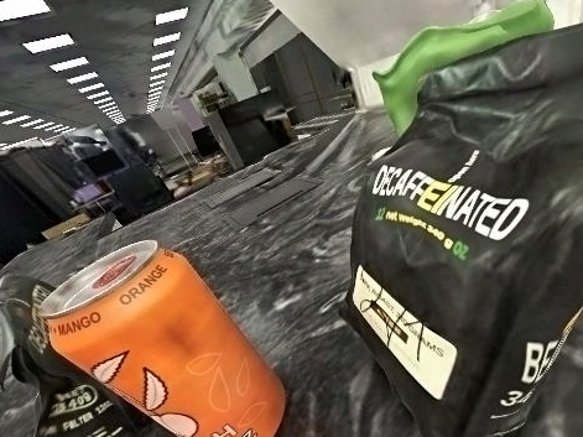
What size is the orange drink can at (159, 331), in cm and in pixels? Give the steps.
Real size ≈ 15.6 cm
Edges: (76, 273), (282, 417)
Size in pixels = √((282 − 76)² + (417 − 273)²) = 251 px
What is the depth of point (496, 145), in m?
0.13
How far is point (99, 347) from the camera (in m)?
0.11
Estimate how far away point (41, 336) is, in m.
0.20
